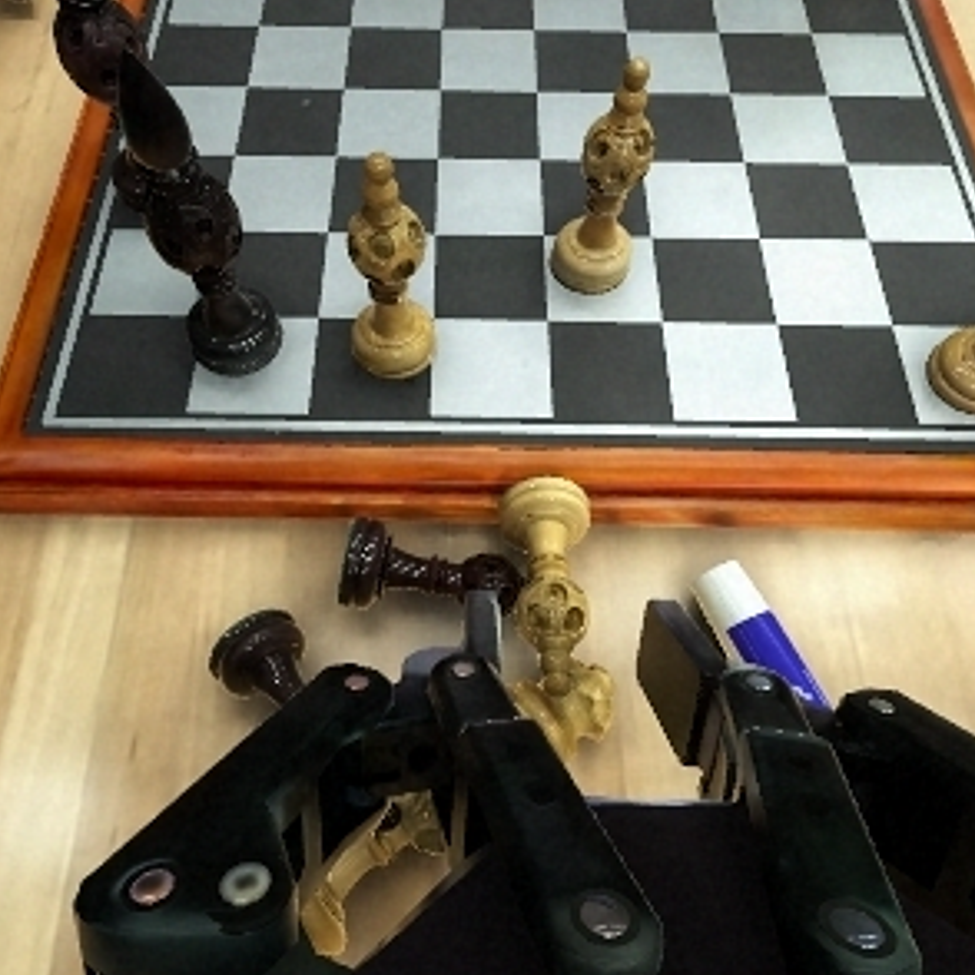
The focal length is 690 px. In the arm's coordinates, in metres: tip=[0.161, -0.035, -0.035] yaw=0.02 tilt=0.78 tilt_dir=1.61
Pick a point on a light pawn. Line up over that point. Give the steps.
Light pawn: at (562, 615)
Going straight down, the gripper lands at: (557, 646)
Error right in the picture ≈ 0.001 m
Error up in the picture ≈ 0.007 m
Picture right, in the arm's axes = (cos(yaw), sin(yaw)) = (cos(0.02), sin(0.02)) = (1.000, 0.020)
Picture up, in the arm's axes = (-sin(yaw), cos(yaw)) = (-0.020, 1.000)
Move = error right × picture right + error up × picture up = 0.001 × (1.000, 0.020) + 0.007 × (-0.020, 1.000) = (0.001, 0.007) m
Goal = tip + move = (0.161, -0.035) + (0.001, 0.007) = (0.162, -0.028) m
Distance to move = √(0.001² + 0.007²) = 0.007 m
Lined up before the move (within 0.02 m)? 0.007 < 0.02, so yes
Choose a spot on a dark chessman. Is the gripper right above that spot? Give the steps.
Dark chessman: at (366, 542)
Going straight down, the gripper lands at: (557, 646)
Error right in the picture ≈ -0.053 m
Error up in the picture ≈ 0.029 m
Picture right, in the arm's axes = (cos(yaw), sin(yaw)) = (cos(0.02), sin(0.02)) = (1.000, 0.020)
Picture up, in the arm's axes = (-sin(yaw), cos(yaw)) = (-0.020, 1.000)
Move = error right × picture right + error up × picture up = -0.053 × (1.000, 0.020) + 0.029 × (-0.020, 1.000) = (-0.054, 0.028) m
Goal = tip + move = (0.161, -0.035) + (-0.054, 0.028) = (0.107, -0.007) m
Distance to move = √((-0.054)² + 0.028²) = 0.061 m
Lined up (within 0.02 m)? 0.061 ≥ 0.02, so no
